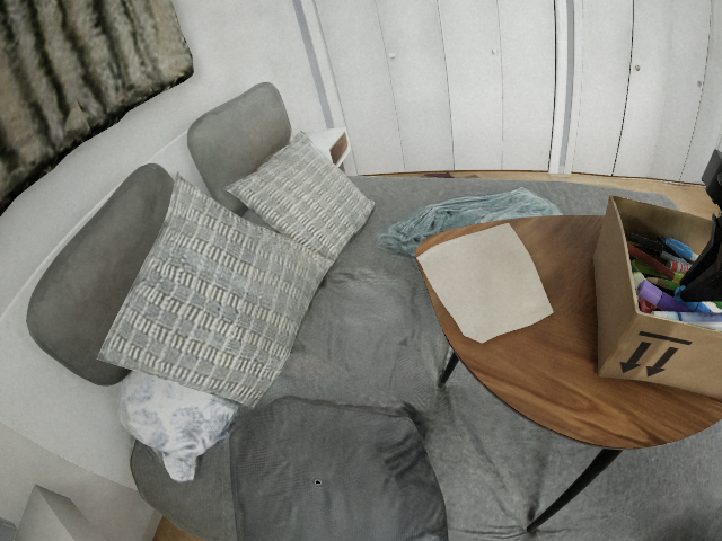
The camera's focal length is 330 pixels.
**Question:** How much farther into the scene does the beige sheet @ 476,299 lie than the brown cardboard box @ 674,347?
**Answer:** 19.0cm.

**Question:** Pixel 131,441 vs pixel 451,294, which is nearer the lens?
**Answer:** Pixel 451,294.

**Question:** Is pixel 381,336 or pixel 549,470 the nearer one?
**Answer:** Pixel 549,470.

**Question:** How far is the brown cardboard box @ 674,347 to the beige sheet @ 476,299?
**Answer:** 24.2cm.

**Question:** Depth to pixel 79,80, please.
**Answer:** 61.0cm.

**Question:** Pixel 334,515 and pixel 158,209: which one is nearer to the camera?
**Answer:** Pixel 334,515.

